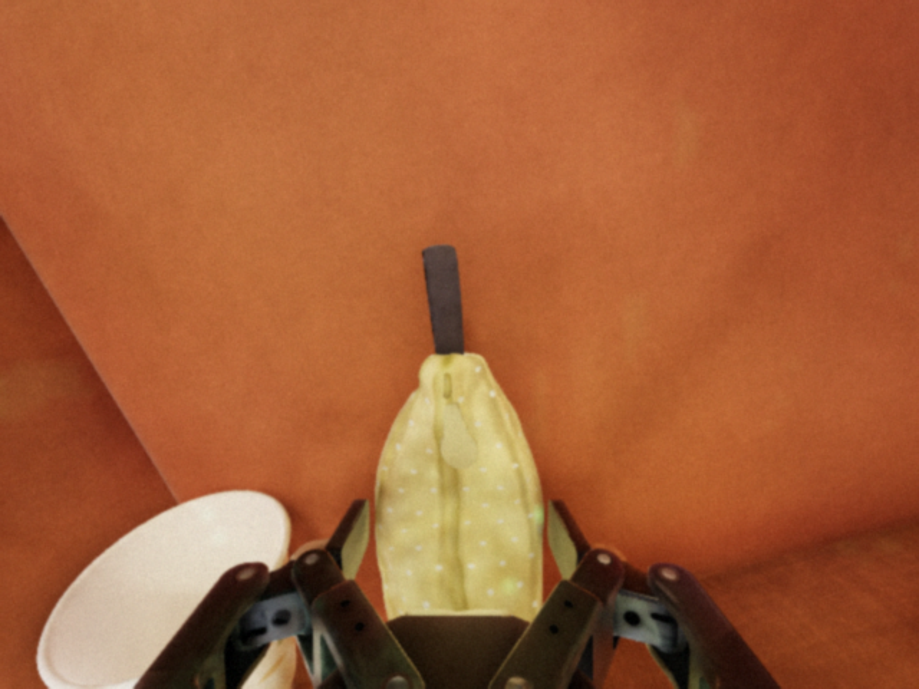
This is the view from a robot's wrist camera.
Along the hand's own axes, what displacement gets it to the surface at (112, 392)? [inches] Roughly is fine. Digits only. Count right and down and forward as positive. (-8, -2, 1)
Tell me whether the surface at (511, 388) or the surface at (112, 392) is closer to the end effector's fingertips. surface at (511, 388)
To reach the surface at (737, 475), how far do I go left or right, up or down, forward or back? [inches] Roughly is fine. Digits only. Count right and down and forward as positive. (6, 0, 1)
